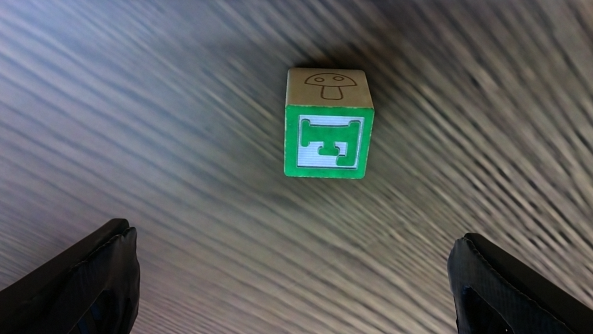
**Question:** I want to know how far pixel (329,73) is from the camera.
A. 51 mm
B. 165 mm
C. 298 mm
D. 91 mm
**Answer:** B. 165 mm

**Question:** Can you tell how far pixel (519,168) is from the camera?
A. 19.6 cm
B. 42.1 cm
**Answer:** A. 19.6 cm

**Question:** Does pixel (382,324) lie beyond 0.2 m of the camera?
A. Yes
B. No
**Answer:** A. Yes

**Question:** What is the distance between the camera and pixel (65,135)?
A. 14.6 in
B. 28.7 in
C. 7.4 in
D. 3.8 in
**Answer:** C. 7.4 in

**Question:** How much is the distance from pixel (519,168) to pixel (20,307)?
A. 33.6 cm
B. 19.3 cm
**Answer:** B. 19.3 cm

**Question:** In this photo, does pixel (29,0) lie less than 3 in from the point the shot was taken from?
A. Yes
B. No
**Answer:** B. No

